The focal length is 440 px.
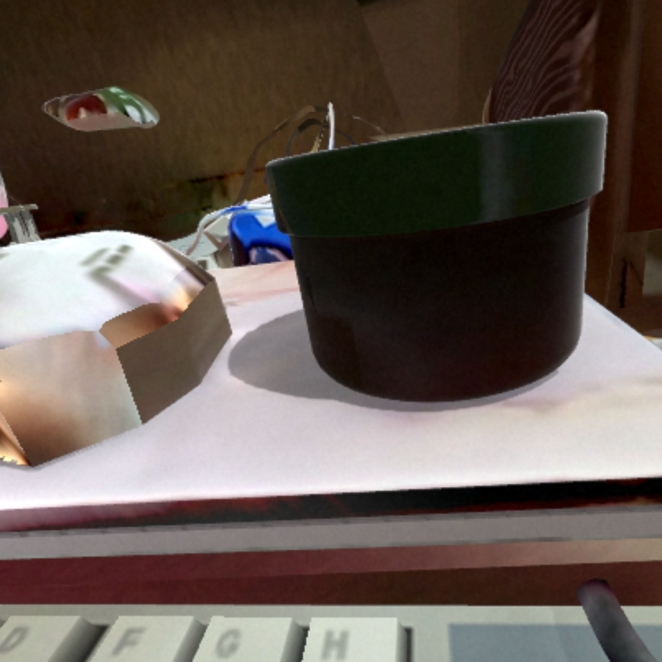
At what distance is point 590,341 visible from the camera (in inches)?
4.57

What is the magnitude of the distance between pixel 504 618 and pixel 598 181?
0.09 meters

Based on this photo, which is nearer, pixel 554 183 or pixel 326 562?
pixel 554 183

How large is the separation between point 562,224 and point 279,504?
3.08 inches

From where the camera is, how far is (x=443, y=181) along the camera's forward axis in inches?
3.01

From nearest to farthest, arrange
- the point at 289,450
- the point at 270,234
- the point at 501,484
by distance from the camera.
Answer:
the point at 501,484
the point at 289,450
the point at 270,234

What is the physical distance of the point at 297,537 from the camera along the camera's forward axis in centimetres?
8.5

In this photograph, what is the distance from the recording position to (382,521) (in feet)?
0.27

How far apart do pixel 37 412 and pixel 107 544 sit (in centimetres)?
3.3

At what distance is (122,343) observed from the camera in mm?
112

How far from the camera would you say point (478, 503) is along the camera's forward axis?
75 millimetres

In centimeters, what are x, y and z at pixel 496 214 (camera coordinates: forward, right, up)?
(7.8, 3.0, 2.1)

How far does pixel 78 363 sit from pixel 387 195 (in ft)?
0.26

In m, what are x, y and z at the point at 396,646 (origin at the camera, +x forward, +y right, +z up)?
(0.071, 0.011, -0.052)

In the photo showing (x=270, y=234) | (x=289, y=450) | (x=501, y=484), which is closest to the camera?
(x=501, y=484)

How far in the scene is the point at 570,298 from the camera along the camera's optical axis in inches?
3.72

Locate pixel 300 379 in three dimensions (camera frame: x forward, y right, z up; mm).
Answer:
(126, -8, -14)

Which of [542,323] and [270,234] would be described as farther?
[270,234]

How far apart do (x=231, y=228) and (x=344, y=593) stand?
25.5cm

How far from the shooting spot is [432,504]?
7.7cm

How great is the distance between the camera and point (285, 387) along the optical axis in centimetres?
12.3

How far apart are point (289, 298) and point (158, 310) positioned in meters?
0.09
